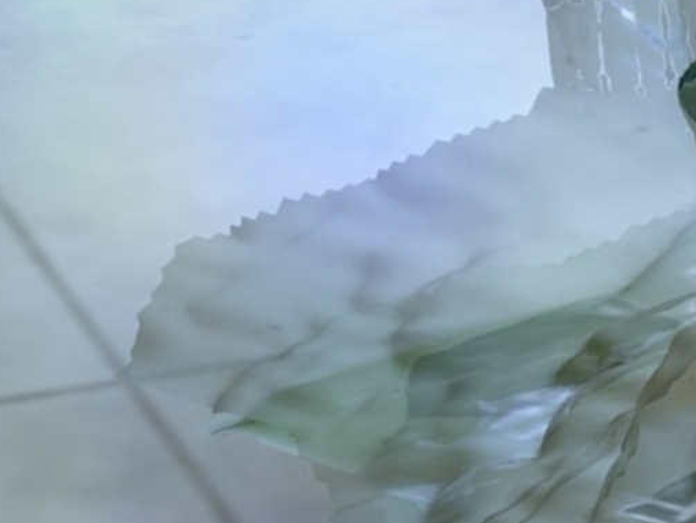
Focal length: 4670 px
the point at (135, 262) depth value - 471 mm
depth reading for the point at (75, 14) - 528 mm
the point at (172, 156) observed depth - 494 mm
